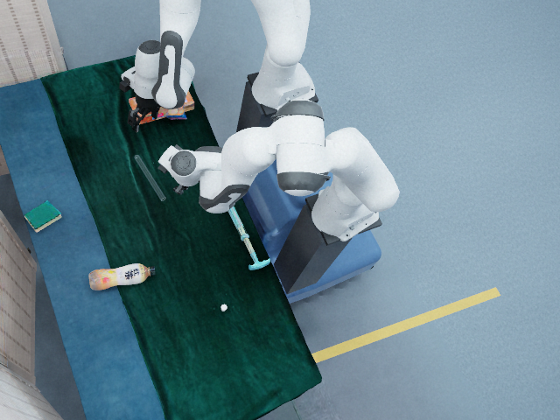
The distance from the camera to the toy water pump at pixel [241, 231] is 6.7 ft.
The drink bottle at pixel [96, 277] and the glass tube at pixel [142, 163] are 1.5 ft apart.
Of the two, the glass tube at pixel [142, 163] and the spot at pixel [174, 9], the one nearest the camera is the spot at pixel [174, 9].
